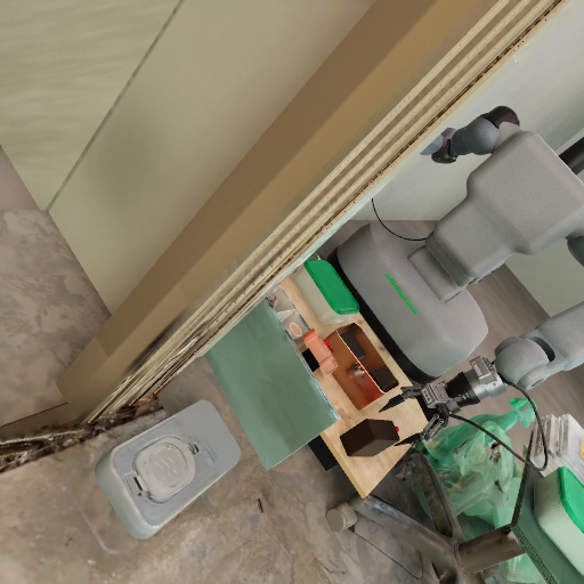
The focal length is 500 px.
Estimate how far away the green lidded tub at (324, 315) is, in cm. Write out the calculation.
Physical size ≈ 17.8 cm
Edges: (294, 275), (341, 321)
Size in the image = √((341 - 294)² + (321 - 275)²) = 66 px
Depth = focal length × physical size / size in the image = 500 × 17.8 / 66 = 134.8 cm
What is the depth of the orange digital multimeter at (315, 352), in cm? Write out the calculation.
Physical size ≈ 9.7 cm
Edges: (304, 333), (328, 374)
Size in the image = √((328 - 304)² + (374 - 333)²) = 48 px
Depth = focal length × physical size / size in the image = 500 × 9.7 / 48 = 101.0 cm
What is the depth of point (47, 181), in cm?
110.1
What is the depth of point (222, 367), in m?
1.144
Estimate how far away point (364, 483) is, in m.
1.044
